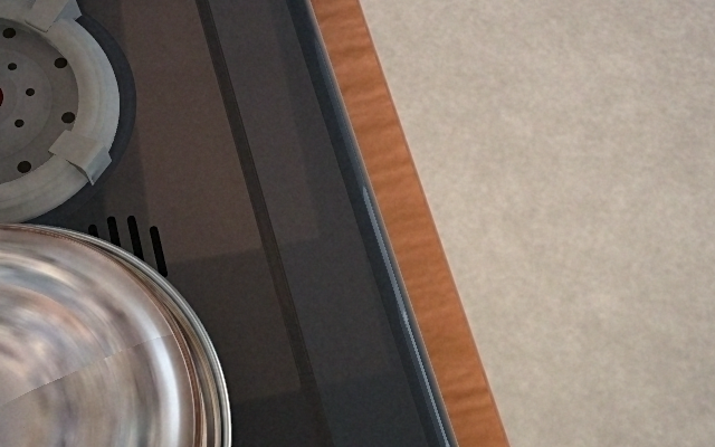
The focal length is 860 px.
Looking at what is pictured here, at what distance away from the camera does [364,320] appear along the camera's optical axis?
0.237 metres

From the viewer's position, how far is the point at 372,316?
23.7 cm

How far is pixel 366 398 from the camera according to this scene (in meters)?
0.228

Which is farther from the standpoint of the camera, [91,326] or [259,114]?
[259,114]

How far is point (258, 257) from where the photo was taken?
0.801ft

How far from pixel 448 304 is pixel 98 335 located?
136 millimetres

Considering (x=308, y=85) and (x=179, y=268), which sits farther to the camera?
(x=308, y=85)

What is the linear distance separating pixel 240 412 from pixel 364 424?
0.108 ft

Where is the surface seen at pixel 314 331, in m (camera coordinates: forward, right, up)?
(0.234, -0.012, -0.030)

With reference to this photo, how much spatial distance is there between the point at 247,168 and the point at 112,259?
0.226ft

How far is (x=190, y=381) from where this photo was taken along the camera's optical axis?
18.8cm

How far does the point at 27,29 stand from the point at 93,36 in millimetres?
20

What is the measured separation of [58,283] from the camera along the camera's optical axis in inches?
7.21

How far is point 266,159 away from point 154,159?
1.31 inches

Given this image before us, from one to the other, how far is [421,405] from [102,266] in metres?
0.092

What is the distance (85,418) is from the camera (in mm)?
173

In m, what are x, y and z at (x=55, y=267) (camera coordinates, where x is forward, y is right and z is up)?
(0.185, -0.065, -0.010)

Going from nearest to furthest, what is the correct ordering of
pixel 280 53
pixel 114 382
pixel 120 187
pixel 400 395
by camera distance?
pixel 114 382, pixel 400 395, pixel 120 187, pixel 280 53

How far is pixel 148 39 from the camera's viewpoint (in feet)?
0.891

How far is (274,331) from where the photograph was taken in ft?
0.773

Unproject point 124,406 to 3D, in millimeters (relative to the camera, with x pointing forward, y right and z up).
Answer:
(176, -48, -38)

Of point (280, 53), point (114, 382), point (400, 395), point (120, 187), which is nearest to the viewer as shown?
point (114, 382)
